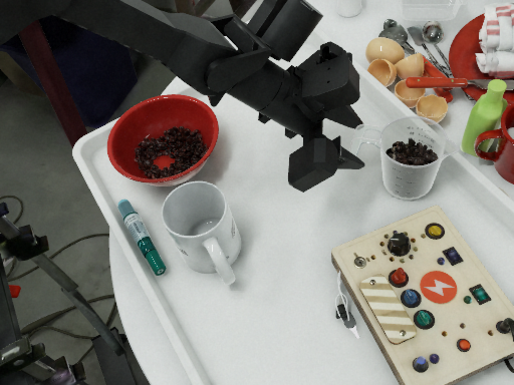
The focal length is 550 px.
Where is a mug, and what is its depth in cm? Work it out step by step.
Pixel: (205, 204)
Endpoints: (181, 185), (231, 283)
Size in pixels = sqrt((231 - 181)^2 + (283 - 185)^2) = 110 px
True size: about 13.6 cm
Distance from the camera = focal length * true size / size in pixels = 550 * 13.6 / 110 = 68.0 cm
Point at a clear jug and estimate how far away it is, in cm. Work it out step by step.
Pixel: (427, 130)
Endpoints: (382, 169), (433, 120)
Size in pixels = sqrt((433 - 382)^2 + (169 - 120)^2) = 71 px
True size: about 8.8 cm
Distance from the camera = focal length * true size / size in pixels = 550 * 8.8 / 71 = 68.2 cm
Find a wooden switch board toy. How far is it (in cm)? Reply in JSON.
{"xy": [406, 307], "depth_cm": 62.5}
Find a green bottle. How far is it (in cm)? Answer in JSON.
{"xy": [485, 111], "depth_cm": 70.4}
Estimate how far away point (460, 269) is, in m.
0.643
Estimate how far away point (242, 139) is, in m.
0.843
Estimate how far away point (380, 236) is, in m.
0.681
